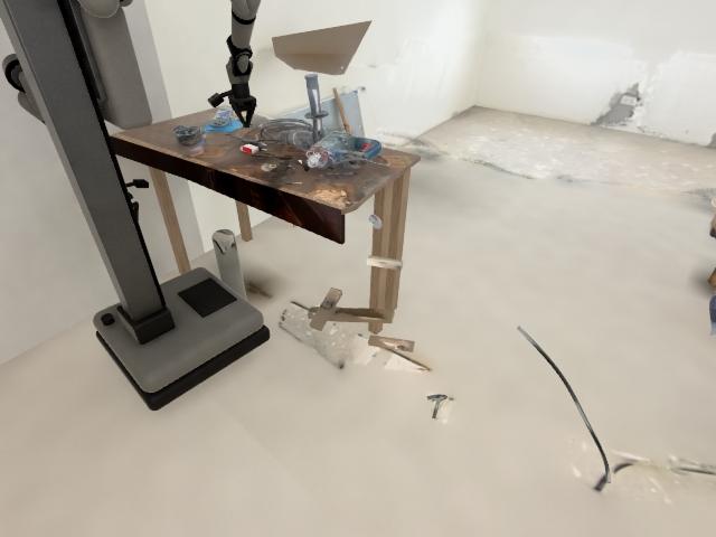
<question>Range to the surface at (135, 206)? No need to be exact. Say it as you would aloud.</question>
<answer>One hundred forty-five centimetres.</answer>
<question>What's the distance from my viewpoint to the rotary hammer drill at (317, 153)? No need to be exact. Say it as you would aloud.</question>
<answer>One hundred thirty centimetres.</answer>
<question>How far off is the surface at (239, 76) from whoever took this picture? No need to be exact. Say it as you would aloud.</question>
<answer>One hundred thirty-one centimetres.</answer>
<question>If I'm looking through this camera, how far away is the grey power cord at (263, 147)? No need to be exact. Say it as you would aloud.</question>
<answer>One hundred forty-eight centimetres.</answer>
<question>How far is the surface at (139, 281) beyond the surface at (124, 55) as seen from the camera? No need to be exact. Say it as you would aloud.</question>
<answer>Thirty-one centimetres.</answer>
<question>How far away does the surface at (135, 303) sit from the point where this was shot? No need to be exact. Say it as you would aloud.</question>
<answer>One hundred thirty-four centimetres.</answer>
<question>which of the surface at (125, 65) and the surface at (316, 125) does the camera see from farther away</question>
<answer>The surface at (316, 125).</answer>
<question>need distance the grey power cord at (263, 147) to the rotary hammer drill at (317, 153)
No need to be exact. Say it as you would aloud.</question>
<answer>Twenty-nine centimetres.</answer>
